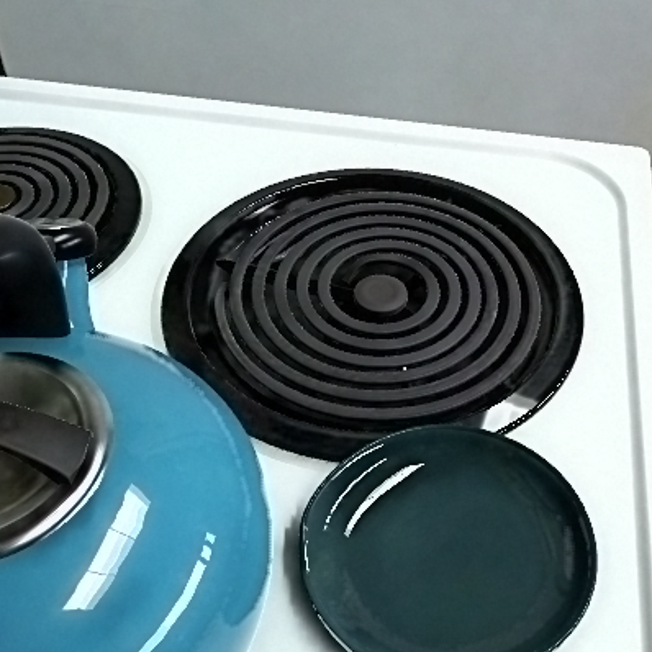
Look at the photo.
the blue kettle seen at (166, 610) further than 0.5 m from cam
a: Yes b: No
b
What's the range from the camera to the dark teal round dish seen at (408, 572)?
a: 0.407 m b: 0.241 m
a
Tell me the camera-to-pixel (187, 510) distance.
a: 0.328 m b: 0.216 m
a
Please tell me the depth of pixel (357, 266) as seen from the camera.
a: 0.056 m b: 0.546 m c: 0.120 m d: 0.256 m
b
